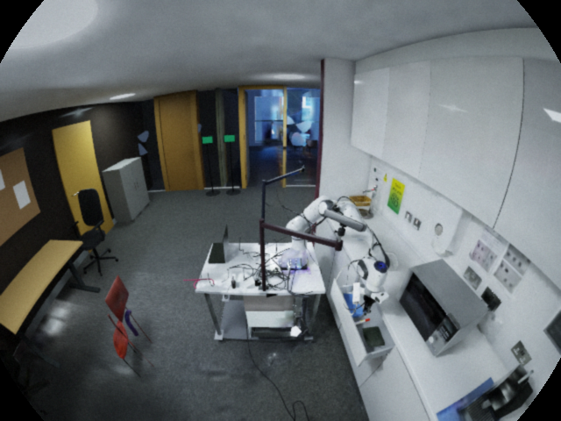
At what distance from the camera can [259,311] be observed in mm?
1556

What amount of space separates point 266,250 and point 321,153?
110.3 cm

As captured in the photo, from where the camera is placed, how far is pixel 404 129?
1.195 meters

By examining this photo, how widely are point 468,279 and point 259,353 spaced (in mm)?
1739

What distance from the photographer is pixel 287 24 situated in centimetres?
91.8

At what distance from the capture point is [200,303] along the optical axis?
6.962 feet

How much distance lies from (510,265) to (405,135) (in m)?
1.018

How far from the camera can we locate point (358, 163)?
218.0 cm

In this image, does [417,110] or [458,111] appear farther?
[417,110]

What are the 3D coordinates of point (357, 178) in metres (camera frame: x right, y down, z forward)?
(0.835, -0.348, 2.258)

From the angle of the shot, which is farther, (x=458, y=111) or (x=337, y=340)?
(x=337, y=340)

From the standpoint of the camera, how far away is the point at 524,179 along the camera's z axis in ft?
1.416

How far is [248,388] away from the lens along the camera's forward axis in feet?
4.348

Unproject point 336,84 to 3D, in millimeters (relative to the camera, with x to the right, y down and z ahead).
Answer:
(529, -1194, 1790)

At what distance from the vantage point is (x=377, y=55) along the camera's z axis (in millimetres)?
1319

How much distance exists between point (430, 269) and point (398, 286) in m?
0.299

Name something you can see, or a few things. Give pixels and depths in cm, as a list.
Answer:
- white cupboard door (371,108): 157.4 cm
- laptop (216,254): 171.4 cm
- silver microwave (440,309): 74.3 cm
- dark green cloth (372,339): 105.9 cm

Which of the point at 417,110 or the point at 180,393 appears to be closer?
the point at 417,110
